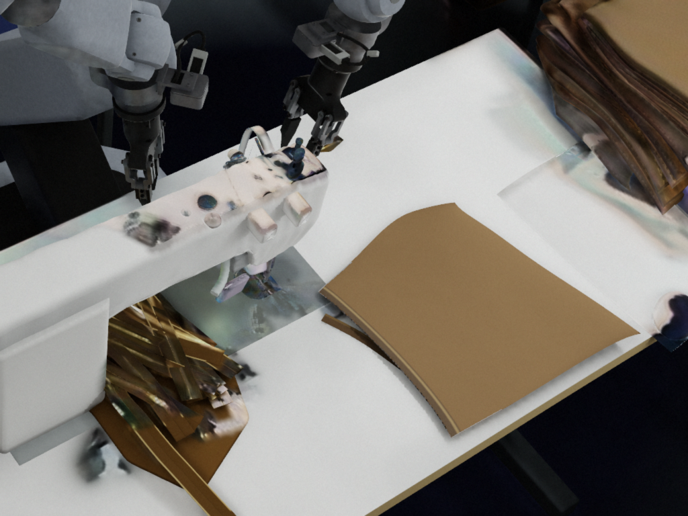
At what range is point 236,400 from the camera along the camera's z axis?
1.986 m

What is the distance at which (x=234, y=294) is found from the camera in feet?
6.650

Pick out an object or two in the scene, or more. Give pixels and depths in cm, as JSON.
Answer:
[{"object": "white sewing machine", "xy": [56, 375], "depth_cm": 183.8}, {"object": "brown strip", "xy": [183, 380], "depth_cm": 196.8}, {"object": "brown fabric panel", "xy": [426, 289], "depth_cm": 213.4}]

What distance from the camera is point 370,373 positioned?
2050 millimetres

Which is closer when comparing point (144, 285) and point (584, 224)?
point (144, 285)

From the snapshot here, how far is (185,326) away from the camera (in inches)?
80.20

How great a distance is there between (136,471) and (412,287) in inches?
19.07

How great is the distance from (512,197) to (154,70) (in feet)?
2.097

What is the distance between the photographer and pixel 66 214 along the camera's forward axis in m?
2.511

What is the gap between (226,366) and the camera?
2.002 meters

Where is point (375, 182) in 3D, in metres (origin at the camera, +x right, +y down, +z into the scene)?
(0.048, -0.114, 2.267)

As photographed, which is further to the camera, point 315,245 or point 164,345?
point 315,245

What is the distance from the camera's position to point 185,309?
2.067m

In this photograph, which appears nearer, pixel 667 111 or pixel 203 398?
pixel 203 398

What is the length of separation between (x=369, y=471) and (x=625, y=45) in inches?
31.47

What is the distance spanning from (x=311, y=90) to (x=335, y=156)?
222 millimetres

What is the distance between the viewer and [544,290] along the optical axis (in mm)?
2149

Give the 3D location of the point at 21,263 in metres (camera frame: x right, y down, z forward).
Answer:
(-0.379, 0.006, 1.770)
